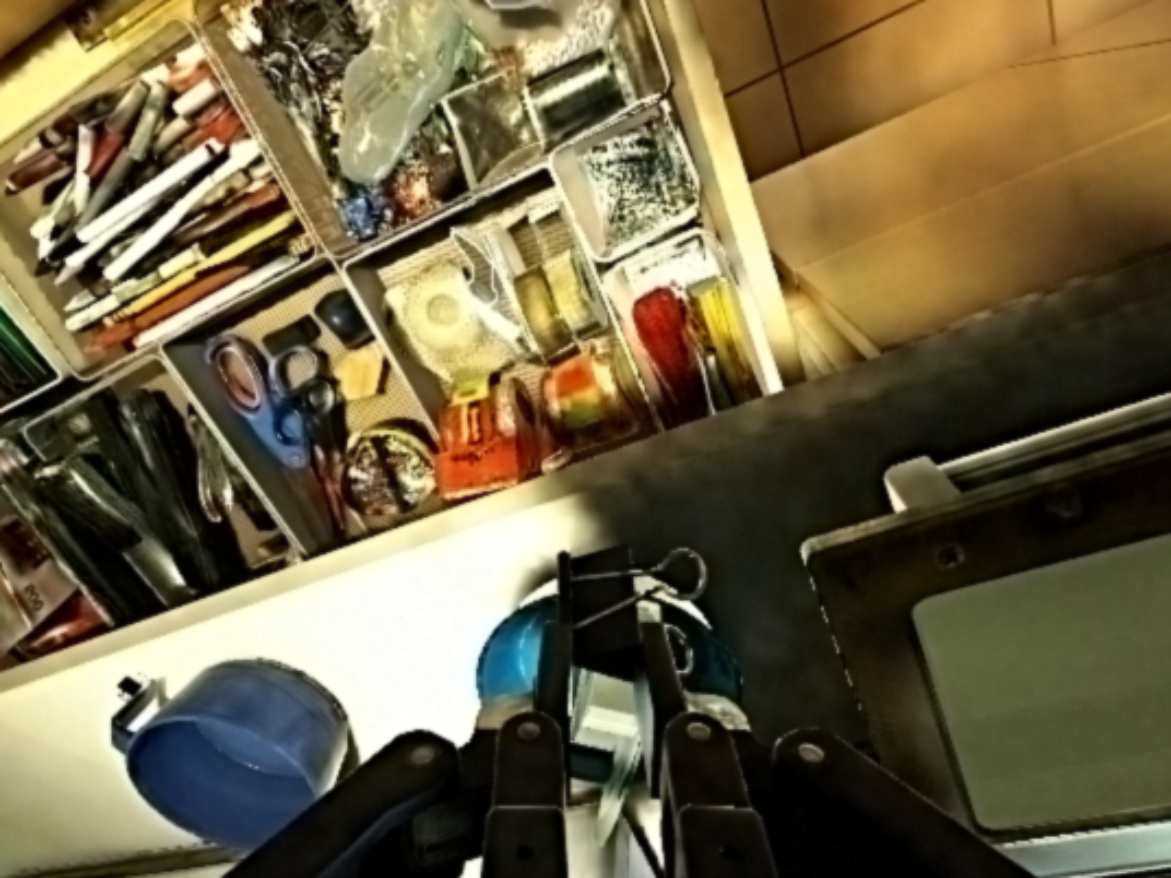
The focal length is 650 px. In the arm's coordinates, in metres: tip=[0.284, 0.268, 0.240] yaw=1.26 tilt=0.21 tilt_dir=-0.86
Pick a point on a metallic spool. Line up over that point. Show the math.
Metallic spool: at (575, 108)
Where the gripper would land: (631, 320)
Error right in the picture ≈ -0.036 m
Error up in the picture ≈ 0.129 m
Picture right, in the arm's axes = (cos(yaw), sin(yaw)) = (cos(1.26), sin(1.26)) = (0.306, 0.952)
Picture up, in the arm's axes = (-sin(yaw), cos(yaw)) = (-0.952, 0.306)
Move = error right × picture right + error up × picture up = -0.036 × (0.306, 0.952) + 0.129 × (-0.952, 0.306) = (-0.134, 0.005) m
New position = tip + move = (0.284, 0.268) + (-0.134, 0.005) = (0.150, 0.273) m
Length of the move = √((-0.134)² + 0.005²) = 0.134 m
Lined up already (within 0.02 m)? 0.134 ≥ 0.02, so no
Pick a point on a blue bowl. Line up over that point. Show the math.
Blue bowl: at (245, 763)
Where the gripper would land: (631, 320)
Error right in the picture ≈ -0.226 m
Error up in the picture ≈ -0.232 m
Picture right, in the arm's axes = (cos(yaw), sin(yaw)) = (cos(1.26), sin(1.26)) = (0.306, 0.952)
Picture up, in the arm's axes = (-sin(yaw), cos(yaw)) = (-0.952, 0.306)
Move = error right × picture right + error up × picture up = -0.226 × (0.306, 0.952) + (-0.232) × (-0.952, 0.306) = (0.152, -0.286) m
New position = tip + move = (0.284, 0.268) + (0.152, -0.286) = (0.436, -0.018) m
Length of the move = √(0.152² + (-0.286)²) = 0.324 m
Lined up already (within 0.02 m)? 0.324 ≥ 0.02, so no
